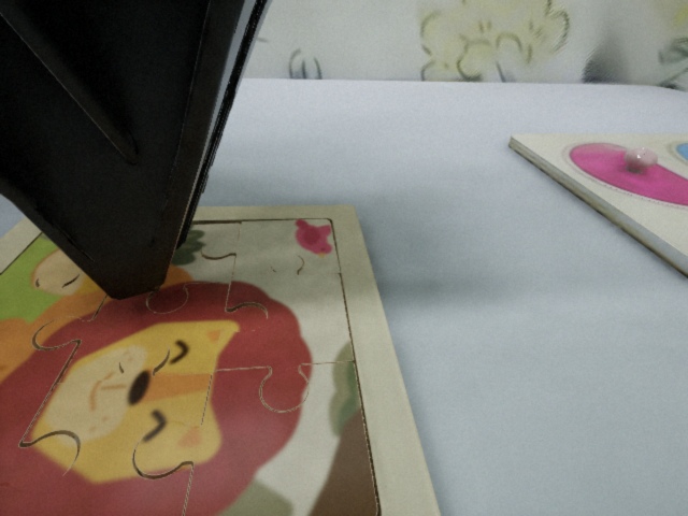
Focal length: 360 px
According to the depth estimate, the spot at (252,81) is 309 mm from the camera.
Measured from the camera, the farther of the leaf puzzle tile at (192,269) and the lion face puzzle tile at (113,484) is the leaf puzzle tile.
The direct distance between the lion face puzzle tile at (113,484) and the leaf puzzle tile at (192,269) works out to 55 mm.
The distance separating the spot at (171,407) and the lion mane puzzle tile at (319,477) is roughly 31 mm.
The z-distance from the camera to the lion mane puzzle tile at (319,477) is 60 mm.
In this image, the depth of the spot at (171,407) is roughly 69 mm.
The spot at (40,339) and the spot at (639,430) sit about 130 mm from each other.
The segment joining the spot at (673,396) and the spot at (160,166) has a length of 120 mm.
